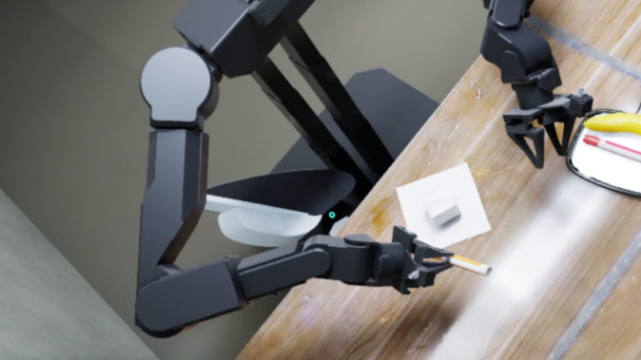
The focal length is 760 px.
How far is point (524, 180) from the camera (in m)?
1.435
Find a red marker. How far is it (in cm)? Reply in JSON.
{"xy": [637, 155], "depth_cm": 135.6}
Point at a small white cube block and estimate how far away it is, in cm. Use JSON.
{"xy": [442, 199], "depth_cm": 141.7}
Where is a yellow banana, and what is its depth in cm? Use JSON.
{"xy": [633, 125], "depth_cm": 136.5}
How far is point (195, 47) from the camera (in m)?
1.280
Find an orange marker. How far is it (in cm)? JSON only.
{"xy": [466, 266], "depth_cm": 126.2}
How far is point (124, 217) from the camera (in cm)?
281.3
